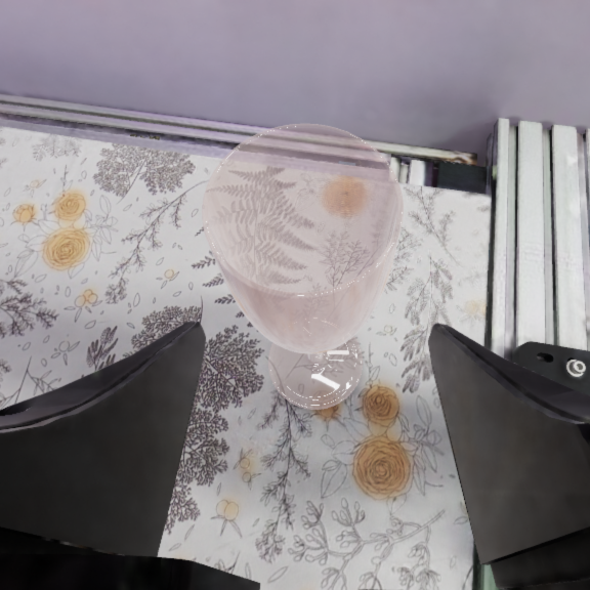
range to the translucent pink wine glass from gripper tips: 5 centimetres
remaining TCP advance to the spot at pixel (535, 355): 6 centimetres
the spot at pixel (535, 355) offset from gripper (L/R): right: 15 centimetres
